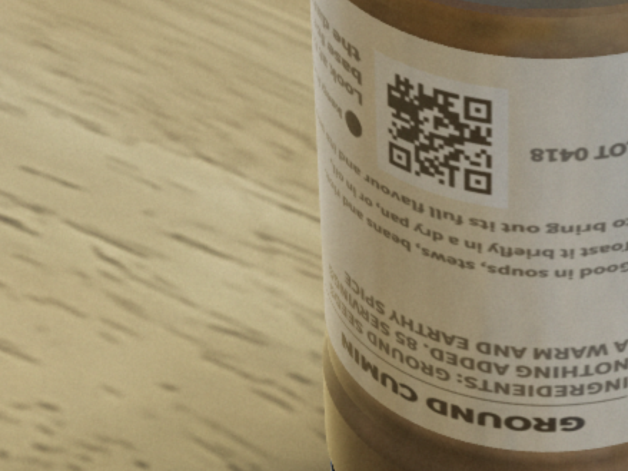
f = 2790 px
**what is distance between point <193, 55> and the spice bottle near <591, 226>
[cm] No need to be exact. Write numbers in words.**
fifteen centimetres

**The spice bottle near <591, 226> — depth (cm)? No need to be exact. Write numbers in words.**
twenty-five centimetres

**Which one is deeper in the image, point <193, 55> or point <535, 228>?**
point <193, 55>

